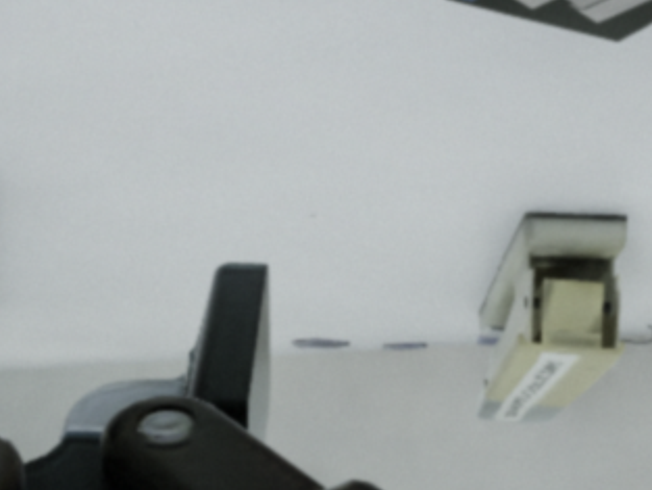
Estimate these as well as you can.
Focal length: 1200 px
1. Depth of point x=296, y=453 from the viewer?
a: 18.8 inches
b: 29.1 inches
b
2. Depth reading at point x=469, y=334?
a: 46.8 inches
b: 26.6 inches
c: 82.1 inches
d: 15.2 inches
b
3. Between point x=167, y=403 and point x=432, y=57, which is further from where the shot was taken?
a: point x=432, y=57
b: point x=167, y=403
a
4. Give me the depth of point x=459, y=180.
a: 16.4 inches
b: 11.7 inches
a
5. From point x=167, y=403, how far is point x=296, y=101?
a: 33.0 inches
b: 9.6 inches
c: 17.8 inches
d: 5.2 inches
b
6. How far back from the lens is point x=296, y=101?
a: 7.4 inches
b: 4.0 inches
c: 13.9 inches
d: 2.1 inches
c
7. depth from camera for point x=219, y=80
a: 13.4 inches
b: 26.5 inches
a
